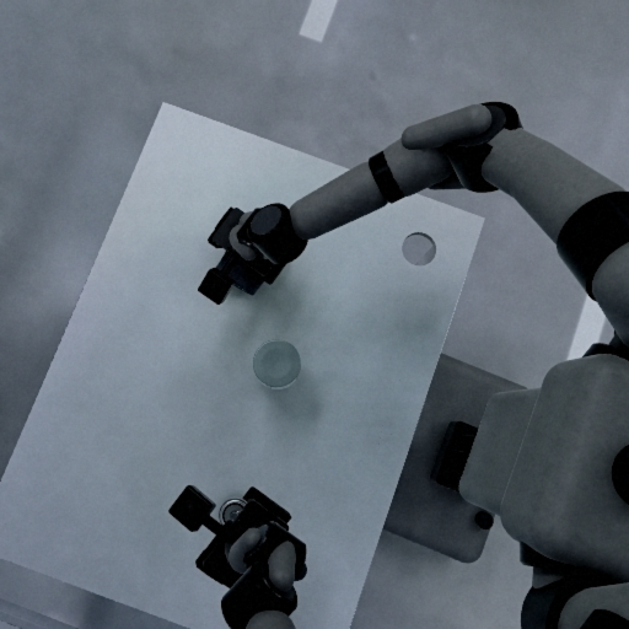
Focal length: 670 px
Quick check: how far is pixel (624, 468) from pixel (607, 179)? Give it in cm.
roughly 26.4 cm
Give me the depth of the green metal bottle at (268, 366). Give it in cm.
roughly 99.4 cm
How far from the camera would you say pixel (607, 179) is? Give it in cm.
roughly 62.6 cm
